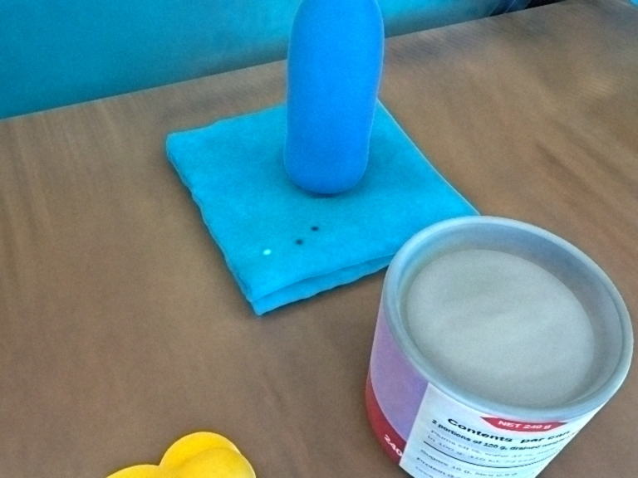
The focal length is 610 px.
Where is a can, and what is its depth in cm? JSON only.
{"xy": [473, 346], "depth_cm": 16.2}
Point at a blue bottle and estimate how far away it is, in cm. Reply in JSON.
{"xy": [316, 128], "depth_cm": 22.3}
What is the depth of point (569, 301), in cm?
17.4
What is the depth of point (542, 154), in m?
0.297
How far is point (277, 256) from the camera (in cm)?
22.0
